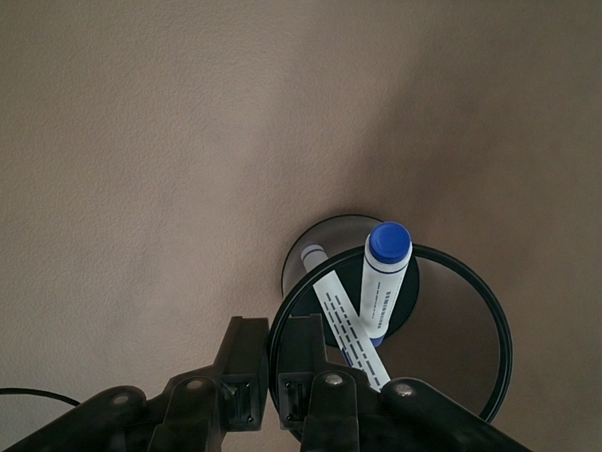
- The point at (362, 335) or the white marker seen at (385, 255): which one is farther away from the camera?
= point at (362, 335)
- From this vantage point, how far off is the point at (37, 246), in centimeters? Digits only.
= 24.4
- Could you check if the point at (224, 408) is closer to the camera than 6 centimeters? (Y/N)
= N
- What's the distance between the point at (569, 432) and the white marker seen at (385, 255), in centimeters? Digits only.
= 24.4
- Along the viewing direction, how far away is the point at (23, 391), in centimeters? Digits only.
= 9.8
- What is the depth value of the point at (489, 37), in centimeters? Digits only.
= 22.6
